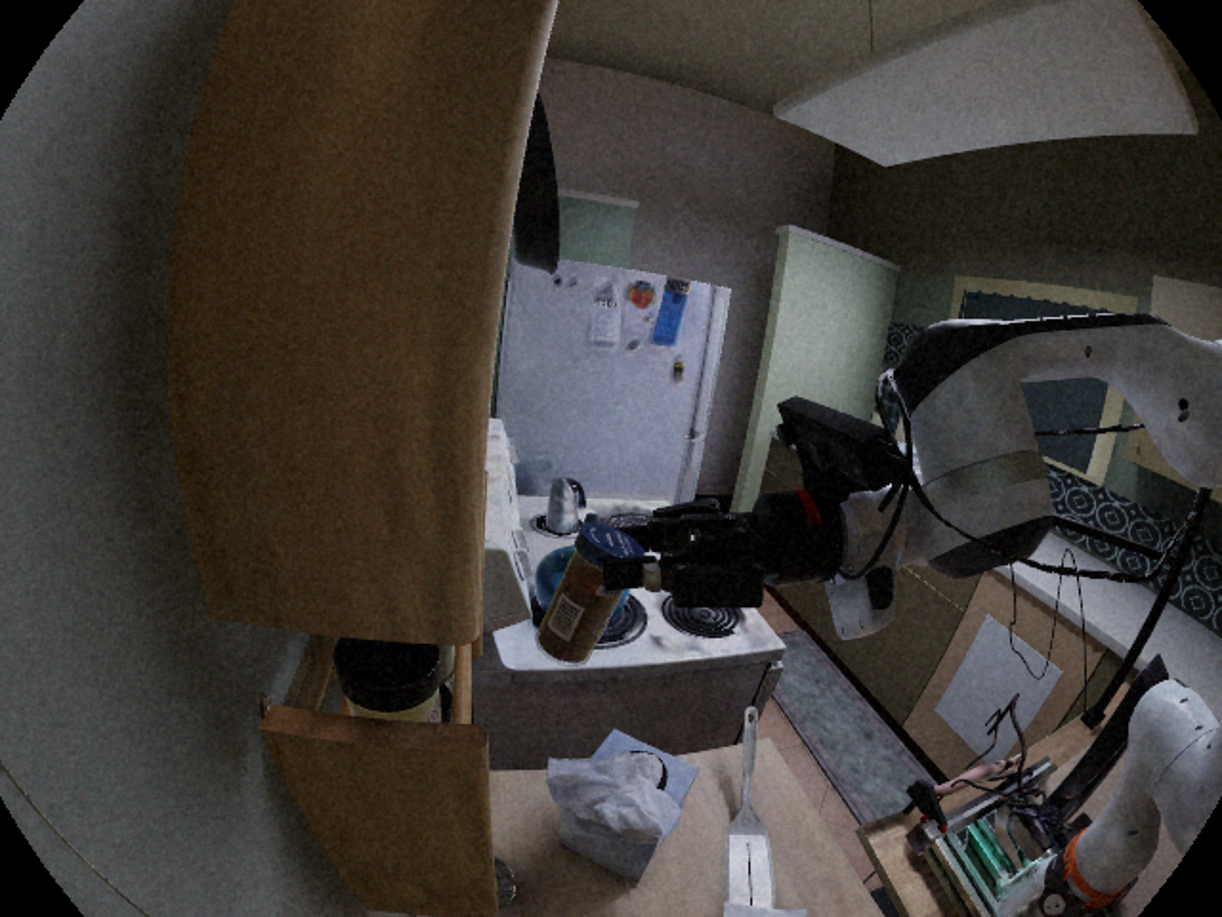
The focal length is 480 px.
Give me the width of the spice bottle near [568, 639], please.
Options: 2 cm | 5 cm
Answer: 5 cm
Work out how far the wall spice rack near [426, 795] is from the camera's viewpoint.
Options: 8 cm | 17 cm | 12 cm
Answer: 17 cm
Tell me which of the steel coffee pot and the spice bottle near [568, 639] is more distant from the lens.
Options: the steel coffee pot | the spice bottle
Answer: the steel coffee pot
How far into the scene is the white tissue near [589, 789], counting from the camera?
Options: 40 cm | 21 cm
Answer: 40 cm
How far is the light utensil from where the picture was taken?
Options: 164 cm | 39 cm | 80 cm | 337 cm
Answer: 39 cm
